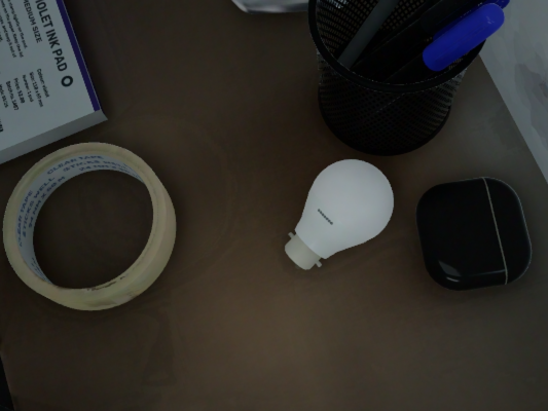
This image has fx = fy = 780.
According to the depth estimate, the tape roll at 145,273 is 42.0 cm from the camera.
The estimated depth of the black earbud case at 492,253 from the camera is 40.6 cm.
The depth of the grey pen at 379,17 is 41.6 cm.
